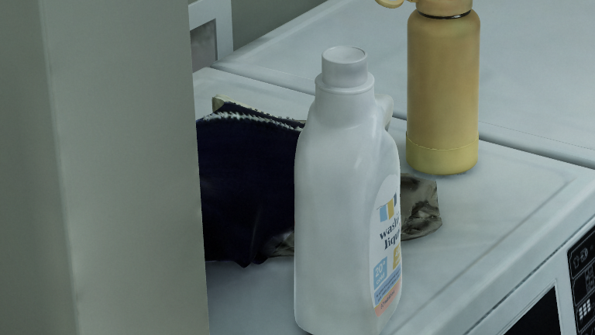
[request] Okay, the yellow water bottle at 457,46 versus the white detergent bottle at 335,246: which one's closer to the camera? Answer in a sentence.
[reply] Of the white detergent bottle at 335,246 and the yellow water bottle at 457,46, the one nearer the lens is the white detergent bottle.
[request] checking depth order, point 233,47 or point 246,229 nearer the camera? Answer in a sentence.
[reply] Of point 233,47 and point 246,229, the lower depth value goes to point 246,229.
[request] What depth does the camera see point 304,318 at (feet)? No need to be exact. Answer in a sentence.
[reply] The image puts point 304,318 at a depth of 5 feet.
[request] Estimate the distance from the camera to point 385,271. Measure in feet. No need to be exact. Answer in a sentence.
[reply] The distance between the lens and point 385,271 is 5 feet.
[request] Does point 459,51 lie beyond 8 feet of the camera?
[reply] Nope
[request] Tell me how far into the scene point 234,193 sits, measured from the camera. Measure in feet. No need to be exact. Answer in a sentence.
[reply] From the lens, point 234,193 is about 5 feet away.
